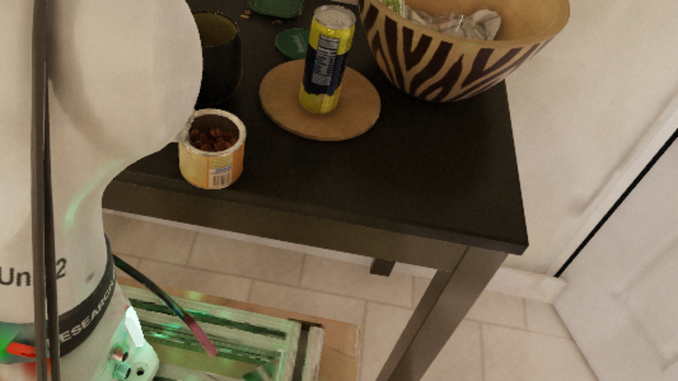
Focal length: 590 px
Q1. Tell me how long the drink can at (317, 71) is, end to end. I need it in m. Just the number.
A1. 0.147

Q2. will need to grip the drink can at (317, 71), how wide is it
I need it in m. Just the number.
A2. 0.055

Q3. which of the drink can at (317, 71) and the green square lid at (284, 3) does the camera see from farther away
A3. green square lid

